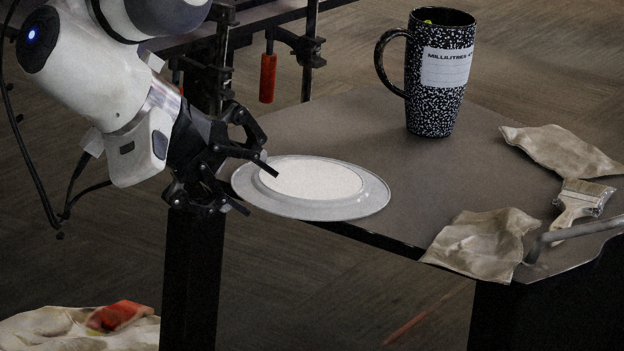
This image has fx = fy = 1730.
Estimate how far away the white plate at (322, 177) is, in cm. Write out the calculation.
Actual size ≈ 19.0 cm
Edges: (230, 180), (390, 196)
Apparent size = √((390 - 230)² + (196 - 180)²) = 161 px
Depth = focal length × actual size / apparent size = 1730 × 19.0 / 161 = 204.2 cm
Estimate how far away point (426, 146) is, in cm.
222.2
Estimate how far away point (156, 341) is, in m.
2.930
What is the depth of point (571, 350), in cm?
208.4
